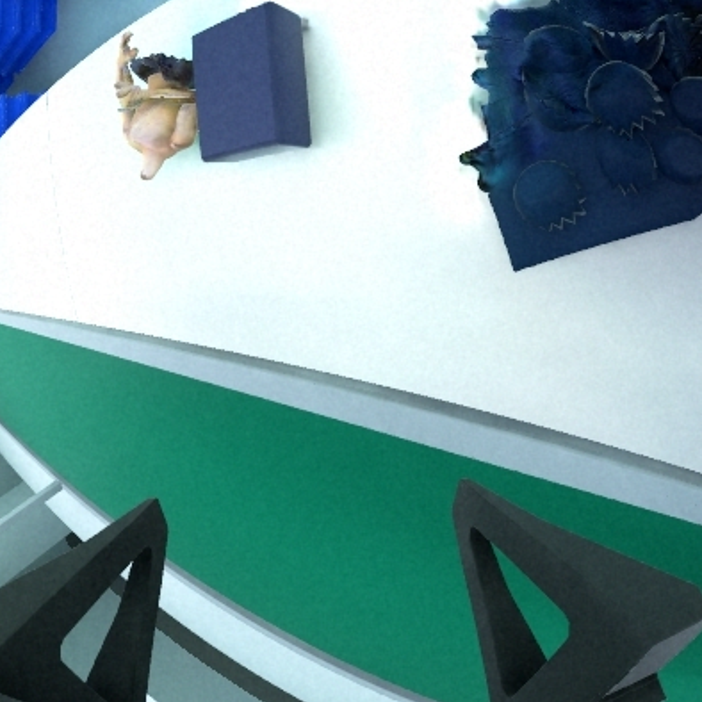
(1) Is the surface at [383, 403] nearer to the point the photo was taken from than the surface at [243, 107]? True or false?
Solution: False.
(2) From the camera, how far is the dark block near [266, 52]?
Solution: ~20.6 cm.
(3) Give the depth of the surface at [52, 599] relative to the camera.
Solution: ~4.6 cm.
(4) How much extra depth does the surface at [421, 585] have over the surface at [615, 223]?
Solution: ~17.4 cm.
